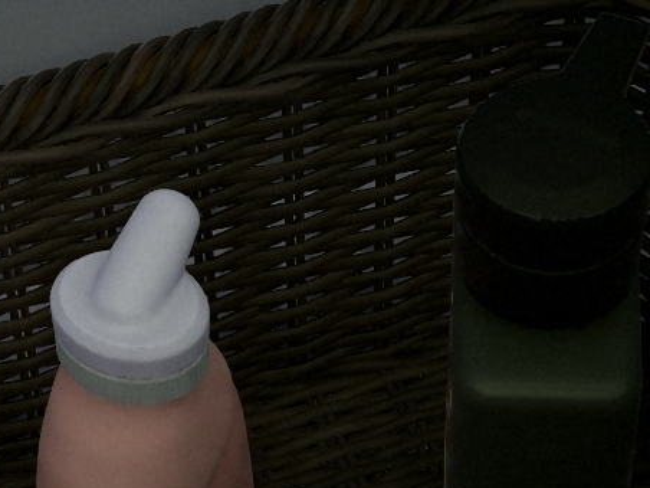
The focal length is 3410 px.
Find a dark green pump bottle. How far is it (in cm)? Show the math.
Pixel: (508, 429)
Endpoints: (446, 428), (635, 435)
Span in pixels = sqrt((635 - 446)**2 + (435 - 428)**2) = 189 px
Real span ~ 3.4 cm
Depth = focal length * real span / span in pixels = 3410 * 3.4 / 189 = 61.3 cm
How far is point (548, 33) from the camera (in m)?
0.688
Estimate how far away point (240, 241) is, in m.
0.700
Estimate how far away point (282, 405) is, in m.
0.731
